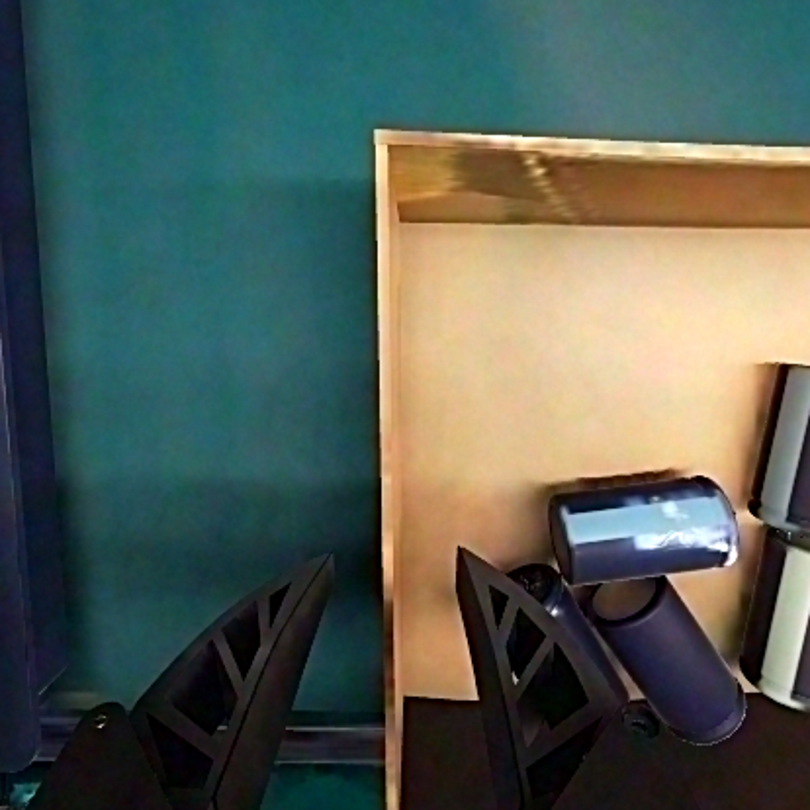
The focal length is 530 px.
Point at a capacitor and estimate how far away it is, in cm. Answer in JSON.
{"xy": [685, 687], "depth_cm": 20.1}
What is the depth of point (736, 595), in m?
0.234
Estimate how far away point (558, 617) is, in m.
0.200
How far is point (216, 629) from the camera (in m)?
0.118
